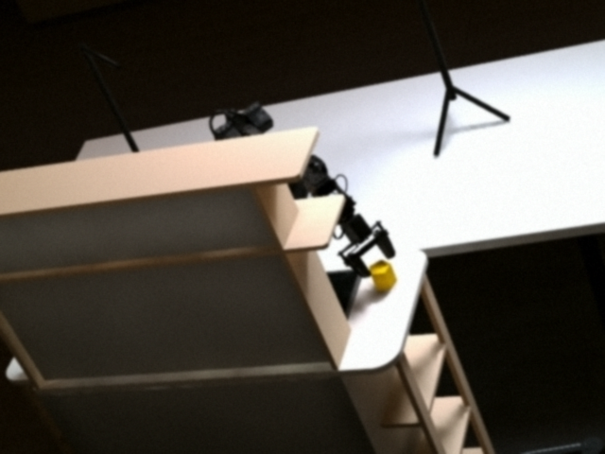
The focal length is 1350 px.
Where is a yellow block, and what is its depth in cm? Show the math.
Position in the image: (388, 279)
Opposite edges: (377, 262), (389, 290)
Apparent size = sqrt((389 - 377)^2 + (290 - 262)^2) = 30 px
Physical size: about 5.3 cm
Distance = focal length * physical size / apparent size = 1350 * 5.3 / 30 = 238.5 cm
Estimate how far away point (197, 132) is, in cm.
326.8
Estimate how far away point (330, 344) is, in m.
2.22
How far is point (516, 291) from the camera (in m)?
3.10
